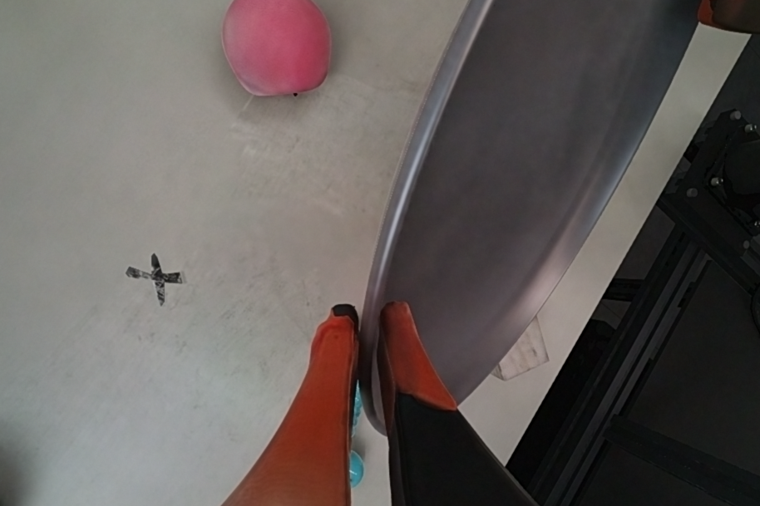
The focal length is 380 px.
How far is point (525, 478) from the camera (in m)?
0.652
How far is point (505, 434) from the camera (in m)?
0.385
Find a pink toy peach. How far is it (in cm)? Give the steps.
Location: (260, 50)
Endpoints: (234, 73), (319, 8)
Apparent size = sqrt((319 - 234)^2 + (73 - 8)^2) = 107 px
Actual size: about 7.6 cm
Depth = focal length * actual size / apparent size = 380 * 7.6 / 107 = 27.0 cm
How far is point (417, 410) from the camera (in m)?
0.074
